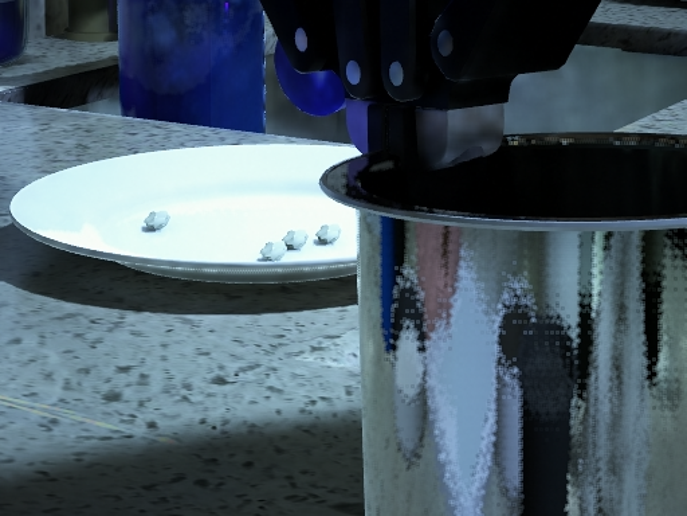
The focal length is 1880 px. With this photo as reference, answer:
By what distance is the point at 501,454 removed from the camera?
0.34m

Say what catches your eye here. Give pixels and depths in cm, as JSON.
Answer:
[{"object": "white plate", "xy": [129, 219], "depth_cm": 86.8}]

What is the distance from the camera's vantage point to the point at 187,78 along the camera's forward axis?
3.810ft

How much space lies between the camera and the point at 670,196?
0.41m

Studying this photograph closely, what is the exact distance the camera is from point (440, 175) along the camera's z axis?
39.9cm

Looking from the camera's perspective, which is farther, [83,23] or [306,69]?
[83,23]

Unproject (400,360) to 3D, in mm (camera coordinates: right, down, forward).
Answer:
(11, 19, 353)

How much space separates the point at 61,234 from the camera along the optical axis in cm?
79.4

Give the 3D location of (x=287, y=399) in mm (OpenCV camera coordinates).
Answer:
(-19, 49, 645)

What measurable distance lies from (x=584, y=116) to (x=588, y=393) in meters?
1.23

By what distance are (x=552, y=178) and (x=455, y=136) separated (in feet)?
0.12

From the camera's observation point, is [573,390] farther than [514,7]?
No

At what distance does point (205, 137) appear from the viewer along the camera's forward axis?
3.528ft

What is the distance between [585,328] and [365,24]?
9.7 centimetres

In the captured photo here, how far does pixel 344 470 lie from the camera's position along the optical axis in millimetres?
582

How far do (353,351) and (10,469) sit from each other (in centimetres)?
16.3

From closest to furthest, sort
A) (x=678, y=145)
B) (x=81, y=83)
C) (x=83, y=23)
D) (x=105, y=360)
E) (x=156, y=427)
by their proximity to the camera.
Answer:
(x=678, y=145) < (x=156, y=427) < (x=105, y=360) < (x=81, y=83) < (x=83, y=23)

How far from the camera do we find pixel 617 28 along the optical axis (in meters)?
1.51
